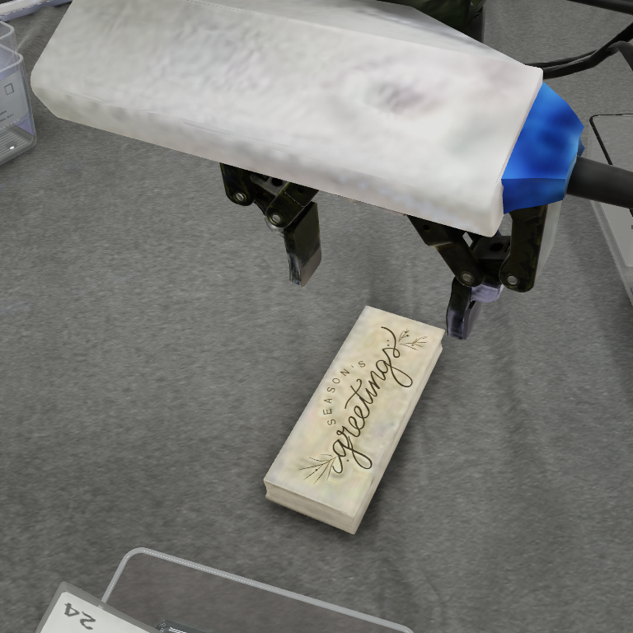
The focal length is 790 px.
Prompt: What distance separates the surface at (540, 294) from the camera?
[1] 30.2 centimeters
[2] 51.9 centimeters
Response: 2

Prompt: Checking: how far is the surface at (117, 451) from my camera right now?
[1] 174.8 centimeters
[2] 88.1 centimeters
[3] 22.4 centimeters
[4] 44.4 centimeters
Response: 4

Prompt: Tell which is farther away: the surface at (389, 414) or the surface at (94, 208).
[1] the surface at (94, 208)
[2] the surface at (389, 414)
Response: 1

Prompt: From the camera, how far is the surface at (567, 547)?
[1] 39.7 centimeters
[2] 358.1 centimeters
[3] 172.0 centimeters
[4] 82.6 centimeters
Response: 1

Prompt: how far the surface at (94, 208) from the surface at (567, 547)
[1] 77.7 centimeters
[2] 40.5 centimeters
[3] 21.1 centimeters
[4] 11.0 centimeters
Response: 2

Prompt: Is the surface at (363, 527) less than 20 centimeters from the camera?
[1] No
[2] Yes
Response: 1

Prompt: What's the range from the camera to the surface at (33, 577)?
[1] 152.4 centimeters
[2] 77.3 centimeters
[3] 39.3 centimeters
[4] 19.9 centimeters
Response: 3

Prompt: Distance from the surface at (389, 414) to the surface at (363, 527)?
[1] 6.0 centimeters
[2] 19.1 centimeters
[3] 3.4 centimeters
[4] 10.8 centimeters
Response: 1

